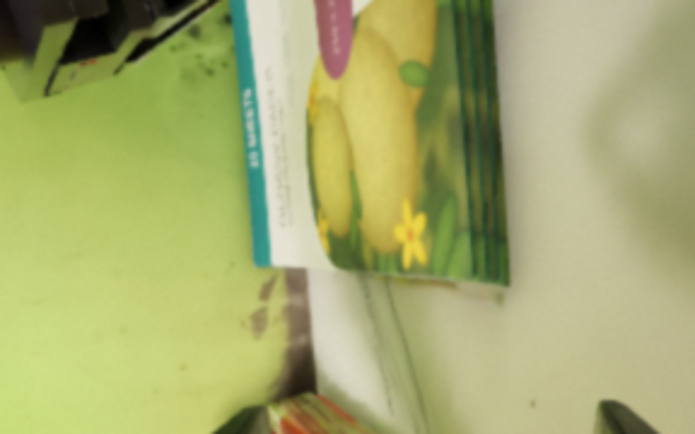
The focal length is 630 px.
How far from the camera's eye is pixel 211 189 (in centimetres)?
51.8

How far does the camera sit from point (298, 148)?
1.399 feet

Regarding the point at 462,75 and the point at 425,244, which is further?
the point at 425,244

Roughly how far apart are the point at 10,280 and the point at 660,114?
0.449 meters

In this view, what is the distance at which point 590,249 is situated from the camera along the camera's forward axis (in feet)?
0.636

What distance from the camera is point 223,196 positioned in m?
0.521

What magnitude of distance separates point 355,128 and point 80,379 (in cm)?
30.4

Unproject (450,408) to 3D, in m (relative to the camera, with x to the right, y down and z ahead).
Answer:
(0.051, 0.095, 0.299)

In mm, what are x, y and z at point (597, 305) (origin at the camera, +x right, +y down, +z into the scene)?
(81, 28, 192)

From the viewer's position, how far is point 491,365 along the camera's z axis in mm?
259

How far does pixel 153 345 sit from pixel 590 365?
381 millimetres

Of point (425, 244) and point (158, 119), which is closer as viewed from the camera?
point (425, 244)

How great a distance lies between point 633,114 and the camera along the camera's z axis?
17.3 centimetres

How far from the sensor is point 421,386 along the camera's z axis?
0.331 metres

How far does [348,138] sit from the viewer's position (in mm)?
330

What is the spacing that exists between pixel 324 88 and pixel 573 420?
22.8 cm

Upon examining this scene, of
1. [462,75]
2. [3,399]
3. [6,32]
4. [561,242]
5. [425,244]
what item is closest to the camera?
[6,32]
